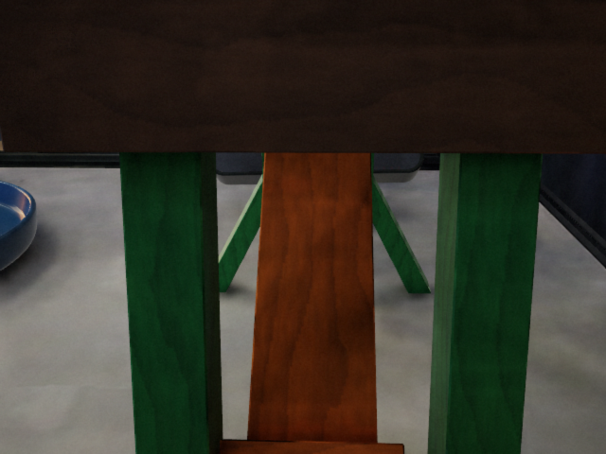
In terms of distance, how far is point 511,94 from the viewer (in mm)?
87

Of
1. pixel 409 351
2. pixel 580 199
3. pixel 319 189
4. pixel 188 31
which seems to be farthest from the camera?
pixel 580 199

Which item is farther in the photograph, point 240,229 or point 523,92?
point 240,229

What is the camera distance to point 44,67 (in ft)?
0.286

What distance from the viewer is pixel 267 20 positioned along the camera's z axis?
0.085 m

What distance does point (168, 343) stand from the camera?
0.105 m

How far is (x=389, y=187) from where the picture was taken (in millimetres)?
631

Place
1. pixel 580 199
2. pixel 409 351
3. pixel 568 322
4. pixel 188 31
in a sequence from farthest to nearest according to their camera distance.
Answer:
pixel 580 199
pixel 568 322
pixel 409 351
pixel 188 31

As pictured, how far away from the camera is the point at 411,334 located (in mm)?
364

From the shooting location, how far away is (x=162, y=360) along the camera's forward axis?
0.105m

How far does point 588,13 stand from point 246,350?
287 mm

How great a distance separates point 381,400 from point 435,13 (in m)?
0.247

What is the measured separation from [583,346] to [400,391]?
0.360ft

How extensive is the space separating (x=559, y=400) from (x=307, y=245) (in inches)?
8.46

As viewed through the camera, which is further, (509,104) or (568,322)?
(568,322)

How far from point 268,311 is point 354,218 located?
2.7 cm

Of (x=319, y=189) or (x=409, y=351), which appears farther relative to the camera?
(x=409, y=351)

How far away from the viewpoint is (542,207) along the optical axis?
574mm

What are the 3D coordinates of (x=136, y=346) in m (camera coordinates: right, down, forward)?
(-0.026, 0.019, 0.105)

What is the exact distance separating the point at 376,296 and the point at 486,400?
30.4cm

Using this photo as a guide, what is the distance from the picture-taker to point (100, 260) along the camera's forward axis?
463mm

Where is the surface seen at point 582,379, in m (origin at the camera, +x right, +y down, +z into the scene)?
(0.134, 0.073, 0.322)

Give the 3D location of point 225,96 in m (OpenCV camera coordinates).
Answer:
(-0.010, -0.017, 0.088)
